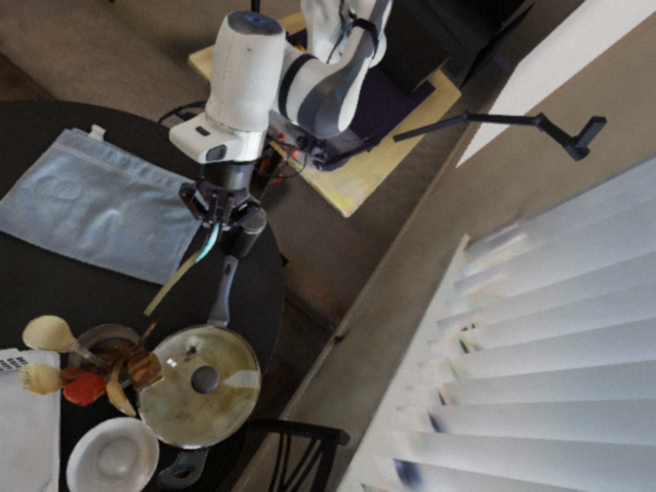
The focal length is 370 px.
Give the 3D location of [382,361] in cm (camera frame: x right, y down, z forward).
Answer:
(18.9, 38.8, 125.3)

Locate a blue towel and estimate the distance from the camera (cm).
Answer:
(58, 209), 98.6 cm

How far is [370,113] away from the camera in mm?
1448

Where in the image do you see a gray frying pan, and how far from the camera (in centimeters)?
[197,461], 84.1 centimeters

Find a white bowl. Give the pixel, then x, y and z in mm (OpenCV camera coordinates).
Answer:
(132,463), at (-424, 477, 847)

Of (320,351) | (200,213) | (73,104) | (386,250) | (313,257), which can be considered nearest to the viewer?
(200,213)

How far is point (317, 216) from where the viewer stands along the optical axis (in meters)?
2.22

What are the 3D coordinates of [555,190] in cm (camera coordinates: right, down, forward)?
(68.8, -16.9, 109.4)

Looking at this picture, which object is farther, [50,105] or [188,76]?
[188,76]

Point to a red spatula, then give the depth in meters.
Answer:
(79, 391), 0.704 meters

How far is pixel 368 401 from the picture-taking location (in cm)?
113.4

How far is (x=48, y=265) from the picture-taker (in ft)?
3.07

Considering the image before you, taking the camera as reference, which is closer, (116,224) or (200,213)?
(200,213)

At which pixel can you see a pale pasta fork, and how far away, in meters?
(49, 376), 0.697 meters

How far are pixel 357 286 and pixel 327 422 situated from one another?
968 mm

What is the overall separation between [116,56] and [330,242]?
1523mm

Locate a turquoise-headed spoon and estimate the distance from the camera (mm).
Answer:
(153, 304), 792 mm

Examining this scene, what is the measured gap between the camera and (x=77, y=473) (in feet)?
2.52

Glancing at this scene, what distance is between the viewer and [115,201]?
104.5 cm

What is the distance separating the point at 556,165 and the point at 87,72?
221.1 centimetres

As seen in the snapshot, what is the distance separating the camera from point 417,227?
2.19m

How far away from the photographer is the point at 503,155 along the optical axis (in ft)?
5.84

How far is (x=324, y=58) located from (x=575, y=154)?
681mm
